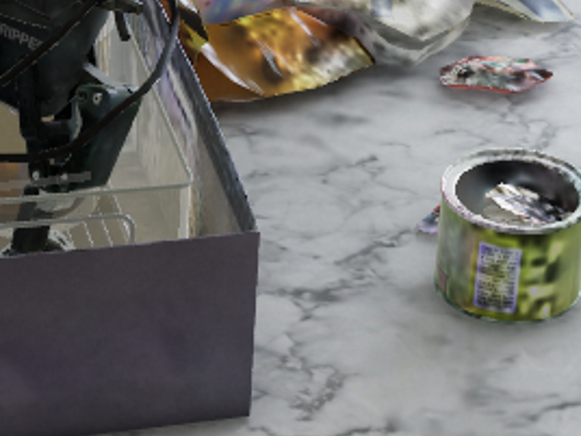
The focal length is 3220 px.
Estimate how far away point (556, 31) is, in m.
2.052
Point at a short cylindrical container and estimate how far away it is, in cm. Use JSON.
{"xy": [486, 259], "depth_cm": 175.0}
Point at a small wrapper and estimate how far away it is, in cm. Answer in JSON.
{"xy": [521, 74], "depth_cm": 198.1}
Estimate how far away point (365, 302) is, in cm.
178.0
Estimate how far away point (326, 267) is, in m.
1.807
